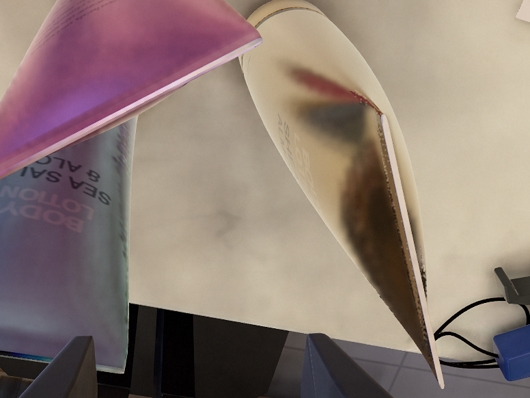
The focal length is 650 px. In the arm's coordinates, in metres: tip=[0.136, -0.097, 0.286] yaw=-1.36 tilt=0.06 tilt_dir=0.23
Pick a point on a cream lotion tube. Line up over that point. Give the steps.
Cream lotion tube: at (299, 70)
Where the gripper would land: (188, 42)
Error right in the image ~ 0.032 m
Error up in the image ~ 0.023 m, after correcting for the viewing angle (in raw pixels, the point is below the landing spot)
Image right, in the arm's axes = (cos(yaw), sin(yaw)) = (cos(-1.36), sin(-1.36)) = (0.209, -0.978)
Image up, in the arm's axes = (-sin(yaw), cos(yaw)) = (0.978, 0.209)
Move = error right * image right + error up * image up = 0.032 * (0.209, -0.978) + 0.023 * (0.978, 0.209) = (0.029, -0.026) m
Goal = tip + move = (0.136, -0.097) + (0.029, -0.026) = (0.165, -0.123) m
Distance to move = sqrt(0.029**2 + (-0.026)**2) = 0.039 m
Lined up before the move (within 0.02 m)? 0.039 >= 0.02, so no
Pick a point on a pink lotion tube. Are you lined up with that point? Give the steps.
Pink lotion tube: at (75, 70)
Where the gripper would land: (188, 42)
Error right in the image ~ -0.026 m
Error up in the image ~ 0.035 m, after correcting for the viewing angle (in raw pixels, the point is below the landing spot)
Image right, in the arm's axes = (cos(yaw), sin(yaw)) = (cos(-1.36), sin(-1.36)) = (0.209, -0.978)
Image up, in the arm's axes = (-sin(yaw), cos(yaw)) = (0.978, 0.209)
Move = error right * image right + error up * image up = -0.026 * (0.209, -0.978) + 0.035 * (0.978, 0.209) = (0.029, 0.033) m
Goal = tip + move = (0.136, -0.097) + (0.029, 0.033) = (0.165, -0.064) m
Distance to move = sqrt(0.029**2 + 0.033**2) = 0.044 m
Lined up (within 0.02 m)? 0.044 >= 0.02, so no
